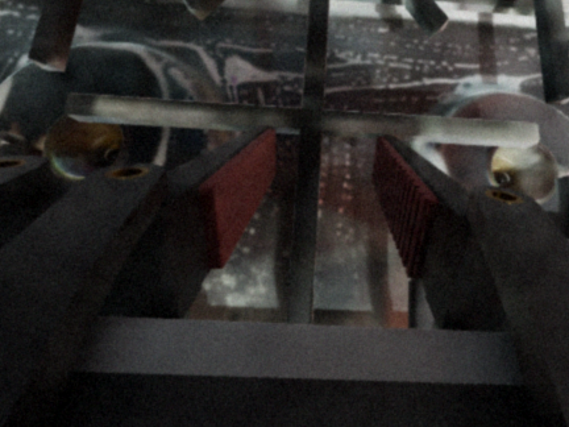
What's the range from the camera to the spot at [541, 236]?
~3.0 cm.
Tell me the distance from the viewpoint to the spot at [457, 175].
~14.5 cm.
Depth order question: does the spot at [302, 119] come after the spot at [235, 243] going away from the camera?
Yes.
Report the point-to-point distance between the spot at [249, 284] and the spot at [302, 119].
~9.6 cm.
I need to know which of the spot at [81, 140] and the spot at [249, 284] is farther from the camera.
The spot at [81, 140].
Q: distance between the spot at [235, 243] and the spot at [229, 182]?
~1.7 cm.
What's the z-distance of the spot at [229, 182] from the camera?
~7.0 cm.
